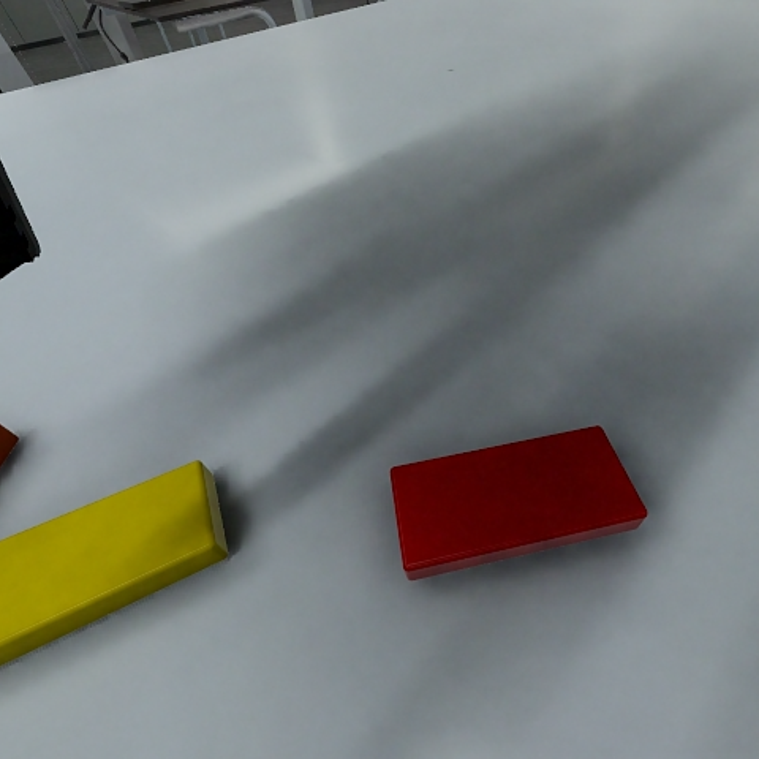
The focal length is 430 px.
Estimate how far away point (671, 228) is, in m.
0.145
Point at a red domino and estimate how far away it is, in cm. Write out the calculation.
Location: (582, 464)
Edges: (397, 525), (626, 472)
Span in pixels = √((626 - 397)² + (525 - 472)²) = 235 px
Physical span ≈ 4.2 cm
Distance from the camera = focal length · physical span / span in pixels = 430 · 4.2 / 235 = 7.7 cm
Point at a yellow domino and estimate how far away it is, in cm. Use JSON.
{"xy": [160, 547], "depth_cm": 7.4}
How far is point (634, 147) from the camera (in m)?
0.188
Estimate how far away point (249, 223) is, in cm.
15.8
